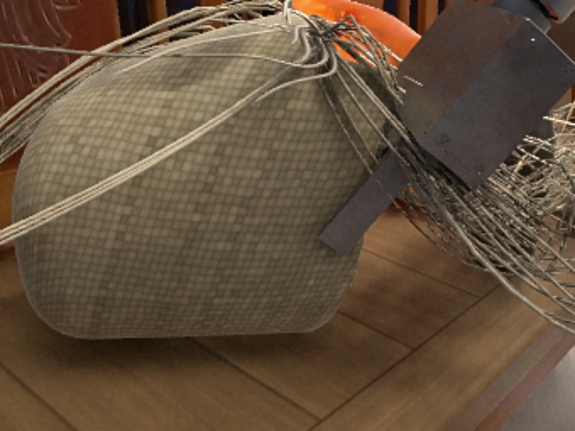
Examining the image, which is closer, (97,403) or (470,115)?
(470,115)

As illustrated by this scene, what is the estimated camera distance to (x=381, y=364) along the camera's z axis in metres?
0.487

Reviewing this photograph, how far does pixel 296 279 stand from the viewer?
0.438 metres

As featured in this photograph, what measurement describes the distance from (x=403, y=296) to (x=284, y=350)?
5.49 inches

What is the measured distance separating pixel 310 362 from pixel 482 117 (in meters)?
0.249

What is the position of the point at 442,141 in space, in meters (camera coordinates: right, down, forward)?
(0.082, -0.039, 0.328)

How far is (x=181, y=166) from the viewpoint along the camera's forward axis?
15.95 inches

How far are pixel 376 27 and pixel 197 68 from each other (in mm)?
466

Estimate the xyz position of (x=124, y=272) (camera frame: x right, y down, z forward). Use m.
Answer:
(-0.105, 0.038, 0.430)

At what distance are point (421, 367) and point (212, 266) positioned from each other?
0.184m

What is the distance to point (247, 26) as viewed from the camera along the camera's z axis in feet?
1.514

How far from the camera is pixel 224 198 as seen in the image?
0.410m

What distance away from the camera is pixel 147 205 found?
411 mm

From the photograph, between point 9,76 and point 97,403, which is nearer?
point 97,403

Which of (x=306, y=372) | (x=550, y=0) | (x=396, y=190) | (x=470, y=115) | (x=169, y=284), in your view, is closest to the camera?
(x=470, y=115)

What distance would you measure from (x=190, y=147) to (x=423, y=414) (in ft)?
0.790

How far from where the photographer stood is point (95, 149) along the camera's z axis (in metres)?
0.411

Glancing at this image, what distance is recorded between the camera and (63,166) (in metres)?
0.412

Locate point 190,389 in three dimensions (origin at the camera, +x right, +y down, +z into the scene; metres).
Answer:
(-0.068, 0.124, 0.459)

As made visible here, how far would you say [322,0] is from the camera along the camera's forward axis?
88.1cm

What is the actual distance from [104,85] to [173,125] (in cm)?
6.9

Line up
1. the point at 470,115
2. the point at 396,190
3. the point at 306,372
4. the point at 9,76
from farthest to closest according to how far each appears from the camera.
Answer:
the point at 9,76, the point at 306,372, the point at 396,190, the point at 470,115

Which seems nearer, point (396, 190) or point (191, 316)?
point (396, 190)
